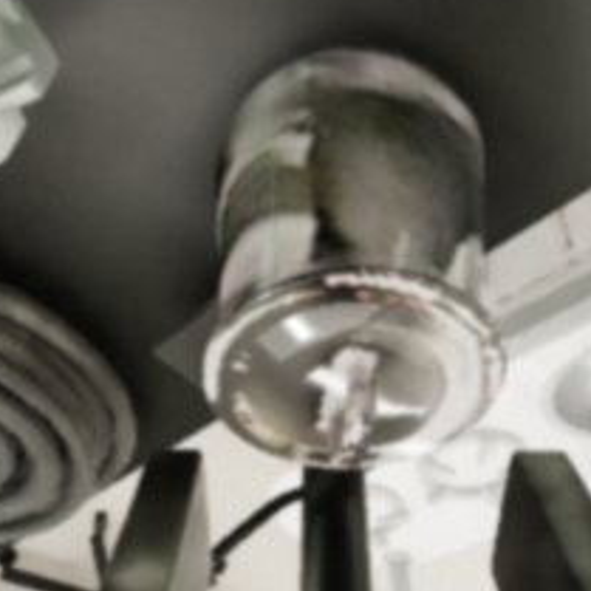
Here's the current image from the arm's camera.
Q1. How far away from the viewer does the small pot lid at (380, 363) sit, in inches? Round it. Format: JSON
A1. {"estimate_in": 4}

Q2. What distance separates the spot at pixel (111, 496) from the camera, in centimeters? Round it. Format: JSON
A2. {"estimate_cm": 163}

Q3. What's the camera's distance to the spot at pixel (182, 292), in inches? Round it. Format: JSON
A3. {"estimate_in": 8}

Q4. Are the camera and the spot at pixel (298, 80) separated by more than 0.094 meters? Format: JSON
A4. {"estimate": true}

